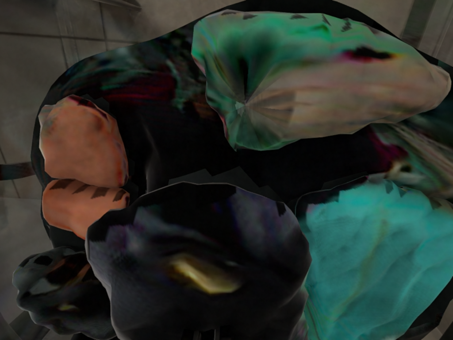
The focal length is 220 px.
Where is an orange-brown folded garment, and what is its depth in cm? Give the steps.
Position in the image: (85, 155)
Edges: (81, 97), (84, 182)
Size in pixels = sqrt((84 - 81)**2 + (182 - 97)**2) = 85 px
Physical size ~ 6.7 cm
Depth = focal length * physical size / size in pixels = 220 * 6.7 / 85 = 17.3 cm
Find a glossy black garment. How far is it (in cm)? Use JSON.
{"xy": [249, 251], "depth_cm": 8.3}
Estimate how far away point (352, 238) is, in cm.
14.1
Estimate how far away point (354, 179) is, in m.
0.149
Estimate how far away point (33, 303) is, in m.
0.182
